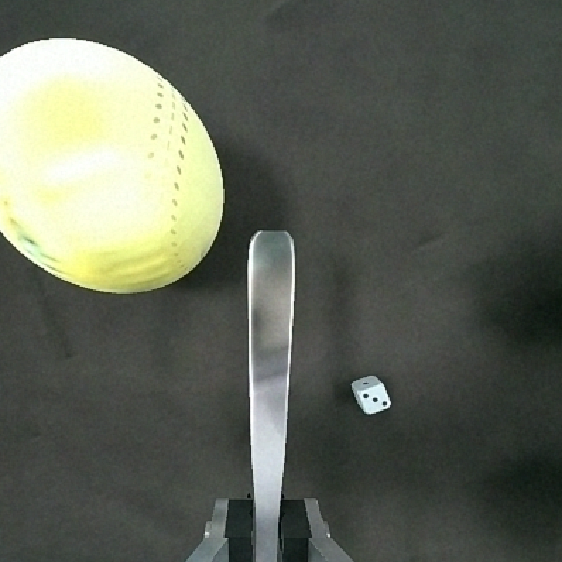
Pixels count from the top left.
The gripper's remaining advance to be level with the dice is 50 millimeters.
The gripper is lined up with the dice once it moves 68 millimeters to the right and 22 millimeters up.
